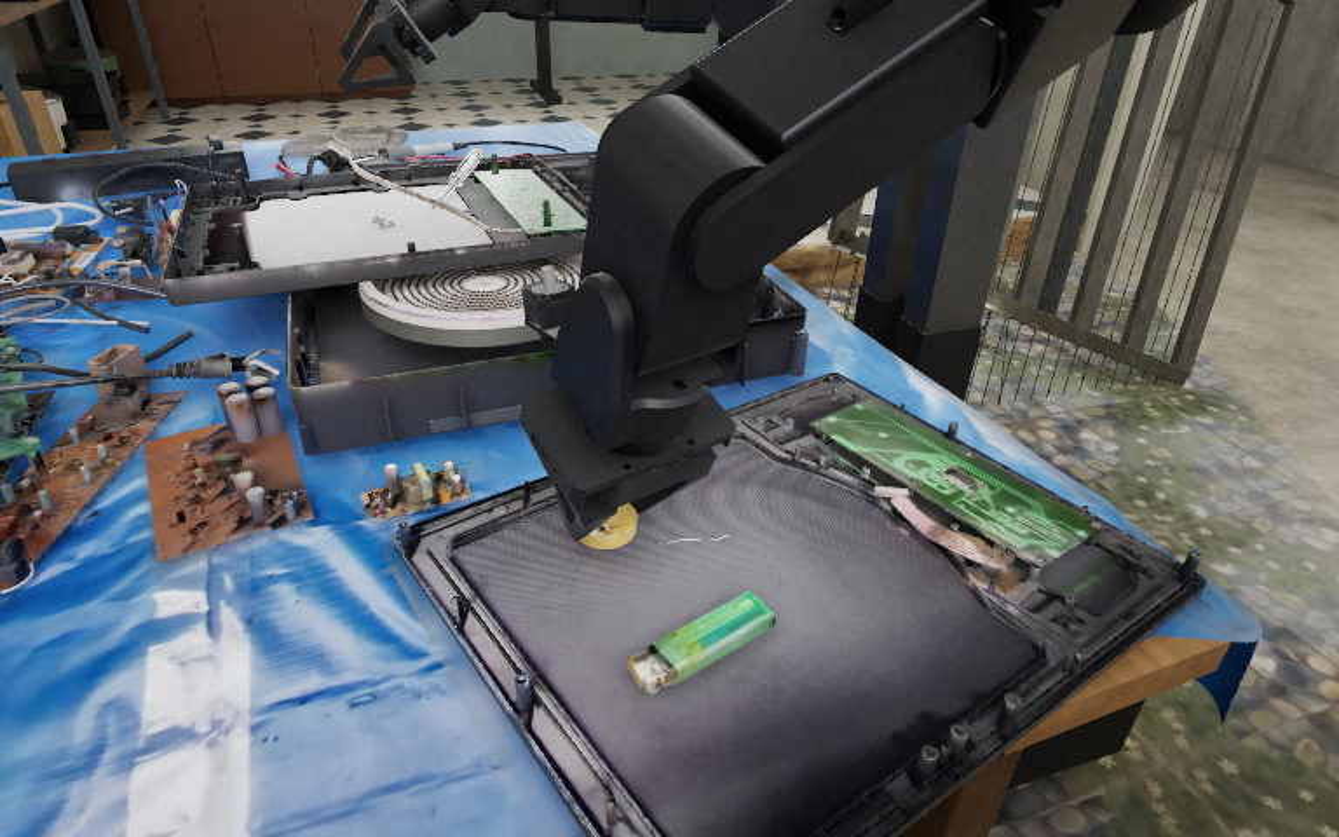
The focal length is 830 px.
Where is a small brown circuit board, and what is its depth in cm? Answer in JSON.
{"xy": [426, 490], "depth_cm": 54.6}
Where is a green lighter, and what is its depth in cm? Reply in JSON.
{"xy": [717, 637], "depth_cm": 43.6}
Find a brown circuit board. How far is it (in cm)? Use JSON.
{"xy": [250, 487], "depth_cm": 53.7}
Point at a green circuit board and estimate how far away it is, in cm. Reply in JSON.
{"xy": [527, 204], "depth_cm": 82.0}
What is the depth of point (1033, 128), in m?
1.814
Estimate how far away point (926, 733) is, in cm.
40.5
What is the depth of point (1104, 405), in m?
2.013
